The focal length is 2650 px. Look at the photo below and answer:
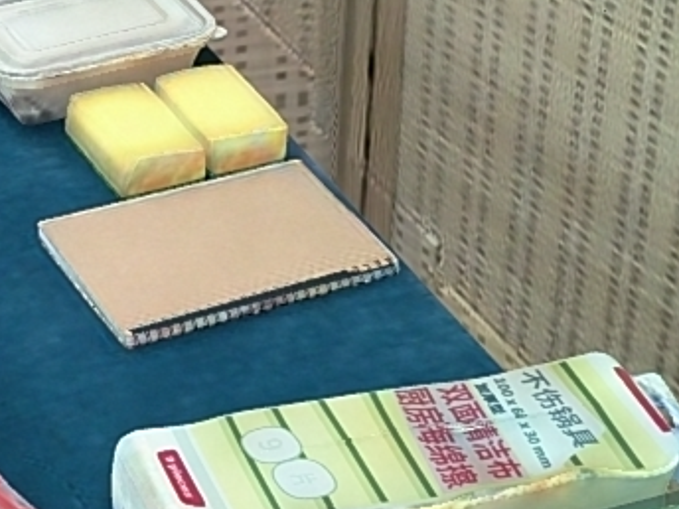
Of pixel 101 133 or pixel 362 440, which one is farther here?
pixel 101 133

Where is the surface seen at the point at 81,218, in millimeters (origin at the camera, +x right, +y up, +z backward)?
(-181, 26, -1858)

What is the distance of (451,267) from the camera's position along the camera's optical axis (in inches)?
97.55

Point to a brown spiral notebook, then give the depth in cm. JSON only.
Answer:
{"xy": [283, 231], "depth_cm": 185.4}

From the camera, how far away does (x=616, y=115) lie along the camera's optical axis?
2.221 m

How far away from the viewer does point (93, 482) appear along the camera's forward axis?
1.632 meters

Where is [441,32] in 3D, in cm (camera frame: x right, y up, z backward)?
(9.0, 19.8, -236.7)

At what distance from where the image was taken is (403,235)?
252.1cm

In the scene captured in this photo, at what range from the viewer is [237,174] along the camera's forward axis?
6.283 ft

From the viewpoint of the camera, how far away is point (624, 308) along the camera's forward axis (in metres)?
2.299

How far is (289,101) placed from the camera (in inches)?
95.67

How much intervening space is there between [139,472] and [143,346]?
0.224 m

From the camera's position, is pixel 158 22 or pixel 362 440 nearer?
pixel 362 440

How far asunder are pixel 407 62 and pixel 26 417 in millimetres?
833

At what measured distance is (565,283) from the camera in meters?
2.351

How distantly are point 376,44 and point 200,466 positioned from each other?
0.968 meters

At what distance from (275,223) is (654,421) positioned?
37.8 centimetres
